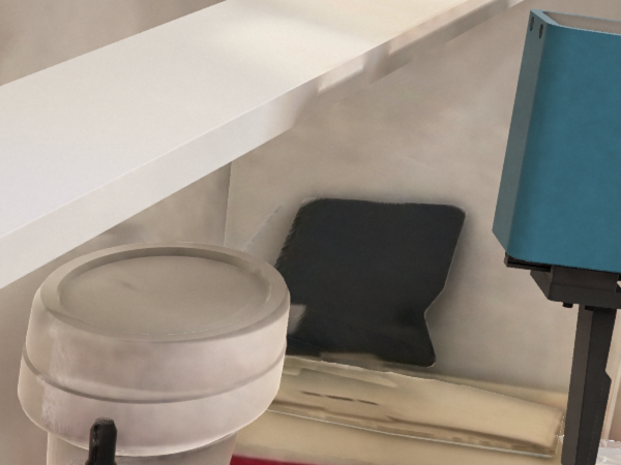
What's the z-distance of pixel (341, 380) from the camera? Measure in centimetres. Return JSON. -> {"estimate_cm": 116.0}
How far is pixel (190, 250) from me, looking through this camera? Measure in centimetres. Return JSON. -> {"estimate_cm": 103.6}
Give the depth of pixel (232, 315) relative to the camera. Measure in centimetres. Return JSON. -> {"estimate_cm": 96.5}
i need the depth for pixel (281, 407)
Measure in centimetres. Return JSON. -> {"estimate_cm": 112.1}
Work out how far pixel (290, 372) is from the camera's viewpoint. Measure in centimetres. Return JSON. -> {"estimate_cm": 116.4}
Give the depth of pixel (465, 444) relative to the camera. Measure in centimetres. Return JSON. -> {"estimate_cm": 110.8}
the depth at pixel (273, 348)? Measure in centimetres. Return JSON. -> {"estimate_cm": 96.9}
